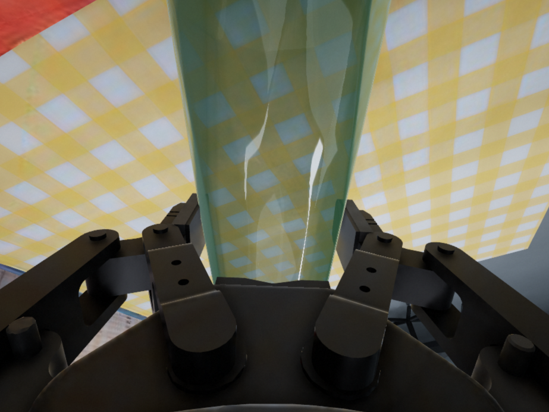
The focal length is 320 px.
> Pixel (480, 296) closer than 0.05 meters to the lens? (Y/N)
N
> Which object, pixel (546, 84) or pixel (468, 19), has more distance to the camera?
pixel (546, 84)
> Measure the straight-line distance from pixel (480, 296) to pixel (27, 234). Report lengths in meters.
0.465
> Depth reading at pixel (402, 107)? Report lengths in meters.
0.300
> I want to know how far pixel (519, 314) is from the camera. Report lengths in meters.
0.078
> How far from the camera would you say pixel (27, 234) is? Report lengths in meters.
0.386
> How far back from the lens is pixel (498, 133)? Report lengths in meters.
0.344
